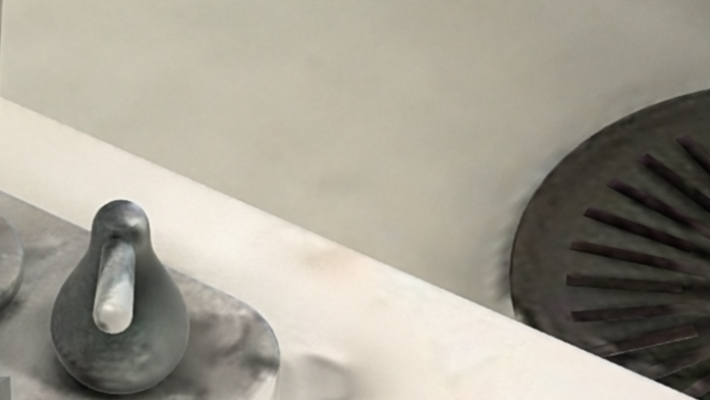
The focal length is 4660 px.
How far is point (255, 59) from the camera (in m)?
1.762
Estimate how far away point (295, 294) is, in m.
1.052
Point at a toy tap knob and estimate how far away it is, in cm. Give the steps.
Pixel: (122, 284)
Edge pixels: (86, 250), (148, 388)
Size in pixels = √((148 - 86)² + (388 - 250)²) = 151 px
Physical size ≈ 3.4 cm
Distance from the camera = focal length × physical size / size in pixels = 4660 × 3.4 / 151 = 104.9 cm
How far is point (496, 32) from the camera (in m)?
1.772
